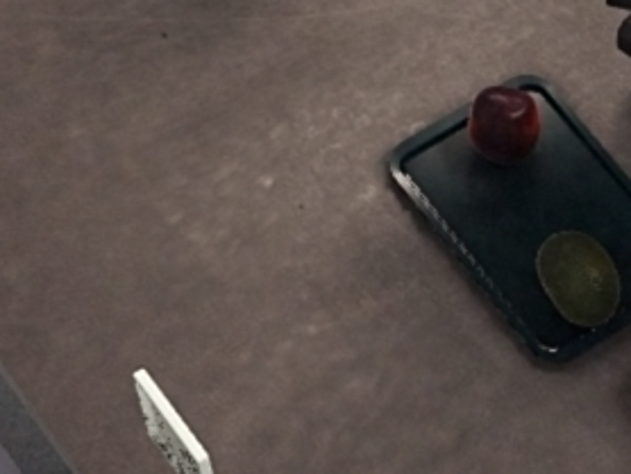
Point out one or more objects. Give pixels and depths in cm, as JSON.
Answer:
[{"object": "green avocado", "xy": [577, 280], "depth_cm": 347.4}, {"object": "dark plum", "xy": [507, 109], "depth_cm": 356.6}]

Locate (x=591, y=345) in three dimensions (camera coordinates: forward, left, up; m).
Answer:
(3.498, -0.232, -0.092)

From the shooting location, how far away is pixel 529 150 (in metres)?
3.59

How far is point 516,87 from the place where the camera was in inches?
143.58

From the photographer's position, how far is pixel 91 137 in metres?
3.68

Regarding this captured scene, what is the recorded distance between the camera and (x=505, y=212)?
3.58 meters

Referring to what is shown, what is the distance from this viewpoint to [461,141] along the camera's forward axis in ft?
11.90

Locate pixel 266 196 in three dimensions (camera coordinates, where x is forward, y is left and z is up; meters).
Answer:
(3.626, 0.042, 0.036)

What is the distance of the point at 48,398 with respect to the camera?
11.608 feet

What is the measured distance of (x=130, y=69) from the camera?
12.183 feet

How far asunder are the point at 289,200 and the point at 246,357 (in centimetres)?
16.0

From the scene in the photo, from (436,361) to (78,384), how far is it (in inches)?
12.02

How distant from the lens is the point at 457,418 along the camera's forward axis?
11.441 feet
